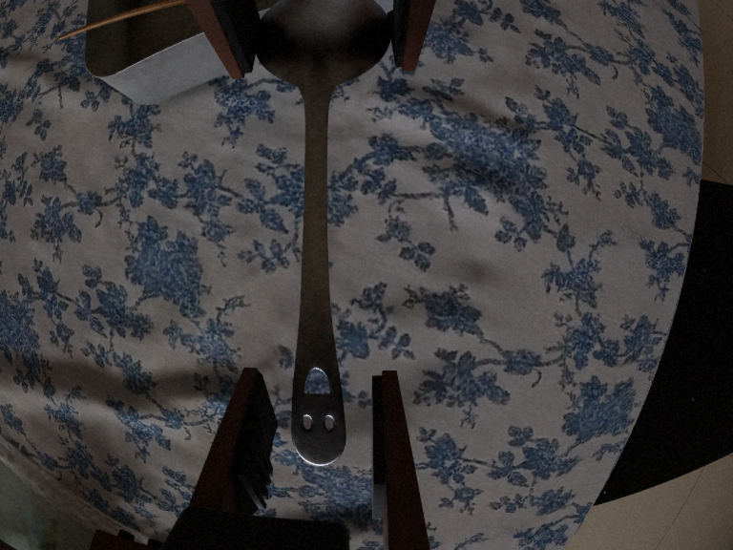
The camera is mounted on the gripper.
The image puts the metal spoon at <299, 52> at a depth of 3.9 inches.
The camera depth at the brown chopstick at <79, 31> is 6.3 inches.
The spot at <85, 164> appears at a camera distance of 8.8 inches.
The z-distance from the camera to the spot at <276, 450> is 9.0 inches.
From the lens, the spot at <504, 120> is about 8.7 inches away.
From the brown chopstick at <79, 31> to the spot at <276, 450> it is 12.1 inches.
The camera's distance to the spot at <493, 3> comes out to 8.6 inches.
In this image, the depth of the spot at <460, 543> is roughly 9.2 inches.
